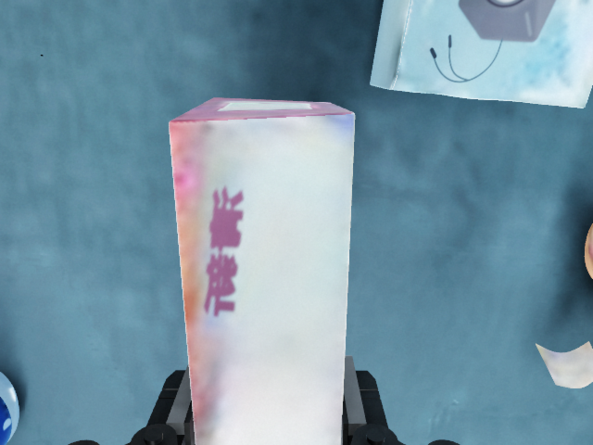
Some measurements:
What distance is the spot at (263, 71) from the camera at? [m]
Approximately 0.283 m.
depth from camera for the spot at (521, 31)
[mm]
Approximately 210 mm.
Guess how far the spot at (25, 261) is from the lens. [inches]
Approximately 12.5 in.
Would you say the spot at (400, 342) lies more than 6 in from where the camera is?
Yes.
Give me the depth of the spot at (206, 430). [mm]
Approximately 146 mm.
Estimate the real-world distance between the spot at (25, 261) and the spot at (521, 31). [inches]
Approximately 12.1 in.
